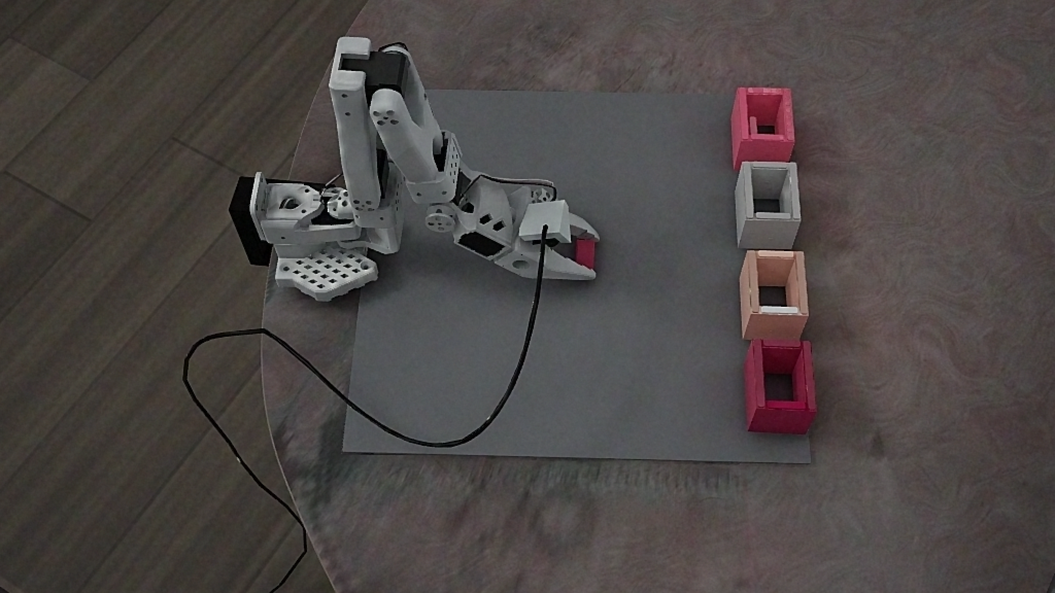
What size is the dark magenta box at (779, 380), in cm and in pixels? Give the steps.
Actual size: about 7.8 cm
Endpoints: (777, 339), (782, 433)
Apparent size = sqrt((782 - 777)^2 + (433 - 339)^2) = 94 px
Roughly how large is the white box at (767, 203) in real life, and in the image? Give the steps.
Actual size: about 7.8 cm
Endpoints: (767, 161), (767, 248)
Apparent size = 248 - 161 = 87 px
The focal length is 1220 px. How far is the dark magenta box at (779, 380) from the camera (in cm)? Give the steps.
Depth = focal length * actual size / apparent size = 1220 * 7.8 / 94 = 101.2 cm
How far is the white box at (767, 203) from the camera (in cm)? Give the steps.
Depth = focal length * actual size / apparent size = 1220 * 7.8 / 87 = 109.4 cm
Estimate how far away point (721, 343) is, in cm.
105.4
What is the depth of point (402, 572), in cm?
96.3
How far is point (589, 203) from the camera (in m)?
1.127
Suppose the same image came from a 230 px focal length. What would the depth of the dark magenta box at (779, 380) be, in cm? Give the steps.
Depth = focal length * actual size / apparent size = 230 * 7.8 / 94 = 19.1 cm
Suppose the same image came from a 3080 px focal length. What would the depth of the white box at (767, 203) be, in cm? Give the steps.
Depth = focal length * actual size / apparent size = 3080 * 7.8 / 87 = 276.1 cm
